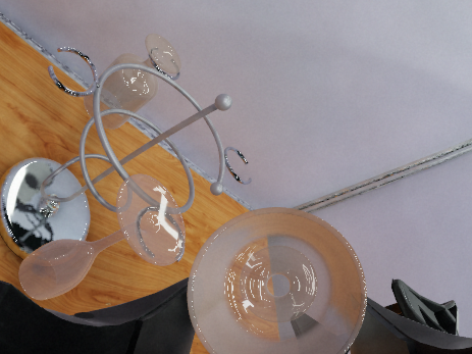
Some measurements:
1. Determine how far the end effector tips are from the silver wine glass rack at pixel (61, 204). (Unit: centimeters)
approximately 35.8 centimeters
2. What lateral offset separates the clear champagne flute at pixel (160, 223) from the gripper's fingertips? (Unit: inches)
3.6 inches to the left
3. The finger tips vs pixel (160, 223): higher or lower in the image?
lower
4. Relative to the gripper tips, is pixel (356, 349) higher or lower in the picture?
lower
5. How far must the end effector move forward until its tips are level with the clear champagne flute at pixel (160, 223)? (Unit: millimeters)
approximately 72 millimeters
